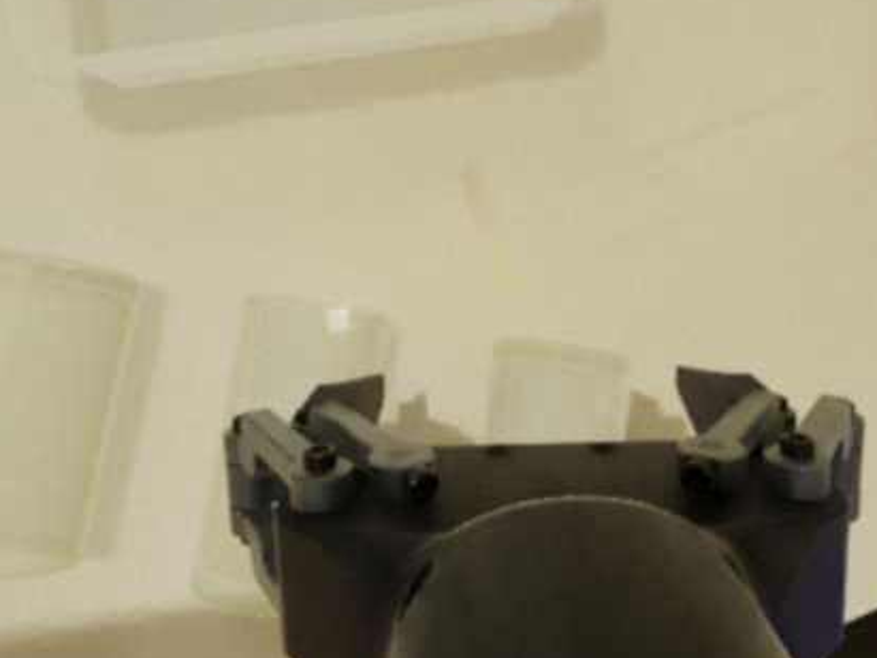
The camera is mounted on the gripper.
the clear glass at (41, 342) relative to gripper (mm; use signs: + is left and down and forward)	178, -1, 37
